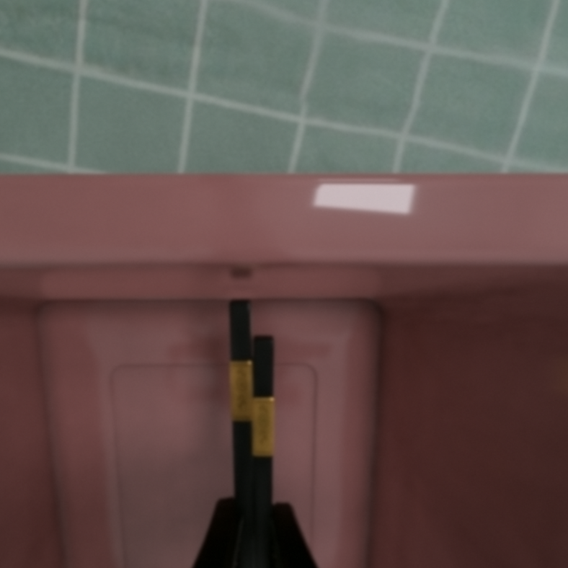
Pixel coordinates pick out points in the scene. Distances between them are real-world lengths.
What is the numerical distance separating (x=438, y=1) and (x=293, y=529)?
0.651 ft

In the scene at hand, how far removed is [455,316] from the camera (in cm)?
10.6

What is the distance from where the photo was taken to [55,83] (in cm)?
11.4

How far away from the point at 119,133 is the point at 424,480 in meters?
0.19

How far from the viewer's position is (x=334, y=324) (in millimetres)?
140

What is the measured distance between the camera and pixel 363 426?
0.15 m

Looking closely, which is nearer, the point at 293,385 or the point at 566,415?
the point at 566,415

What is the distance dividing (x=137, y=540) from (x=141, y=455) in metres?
0.05

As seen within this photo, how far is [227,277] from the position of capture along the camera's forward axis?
0.07 m

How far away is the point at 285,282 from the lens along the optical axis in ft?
0.26

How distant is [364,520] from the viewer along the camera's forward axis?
0.16 m

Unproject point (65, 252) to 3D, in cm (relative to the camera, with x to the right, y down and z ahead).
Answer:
(-3.8, -0.5, 4.8)

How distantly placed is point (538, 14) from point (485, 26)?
0.02 meters

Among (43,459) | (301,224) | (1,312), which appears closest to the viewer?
(301,224)

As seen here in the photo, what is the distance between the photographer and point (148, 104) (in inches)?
4.71

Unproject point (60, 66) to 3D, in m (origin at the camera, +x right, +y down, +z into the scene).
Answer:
(-0.092, -0.090, 0.113)

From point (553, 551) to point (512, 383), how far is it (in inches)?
1.63

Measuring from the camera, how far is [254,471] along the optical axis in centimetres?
9.1

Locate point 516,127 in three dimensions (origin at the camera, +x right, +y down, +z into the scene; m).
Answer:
(0.098, -0.068, 0.140)

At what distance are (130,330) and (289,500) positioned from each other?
0.378 ft

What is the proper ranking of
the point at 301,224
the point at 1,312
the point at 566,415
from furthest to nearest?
the point at 1,312
the point at 566,415
the point at 301,224

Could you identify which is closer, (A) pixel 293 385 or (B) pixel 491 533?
(B) pixel 491 533
